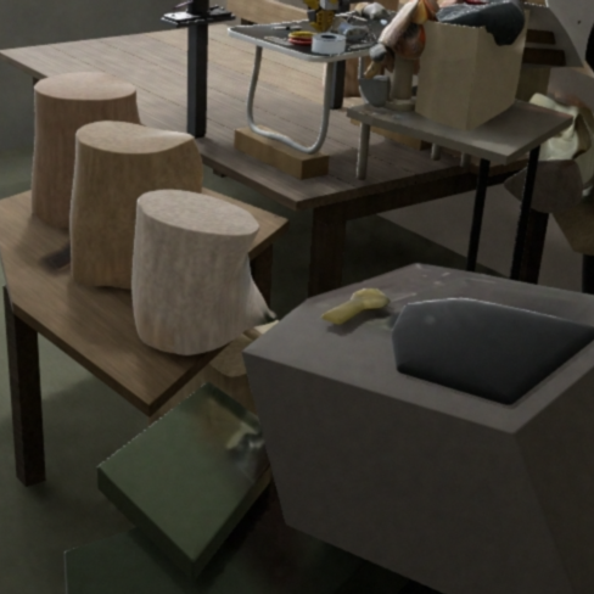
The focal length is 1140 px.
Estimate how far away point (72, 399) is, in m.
3.276
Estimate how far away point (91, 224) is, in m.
2.563
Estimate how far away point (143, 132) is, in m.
2.654
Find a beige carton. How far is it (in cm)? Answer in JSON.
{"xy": [448, 94], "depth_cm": 282.3}
